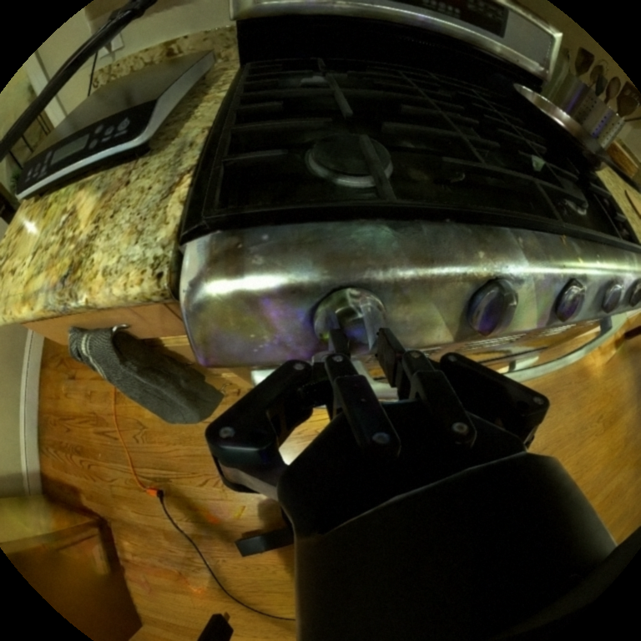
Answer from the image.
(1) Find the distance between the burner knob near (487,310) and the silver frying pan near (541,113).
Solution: around 0.441 m
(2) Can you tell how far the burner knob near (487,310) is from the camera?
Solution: around 0.186 m
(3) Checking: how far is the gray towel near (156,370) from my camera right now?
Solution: around 0.387 m
